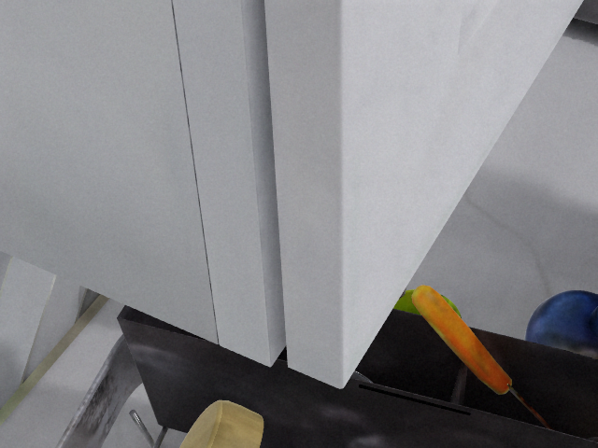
Operator: Quick one: the surface at (x=193, y=332) or the orange handled utensil at (x=484, y=361), which is farther out from the camera?
Robot: The orange handled utensil at (x=484, y=361).
Operator: Identify the one closer to the camera: the surface at (x=451, y=199) or the surface at (x=208, y=114).
Robot: The surface at (x=208, y=114).
Operator: How much distance separates the camera from the surface at (x=193, y=147)?
Robot: 28.3 cm.
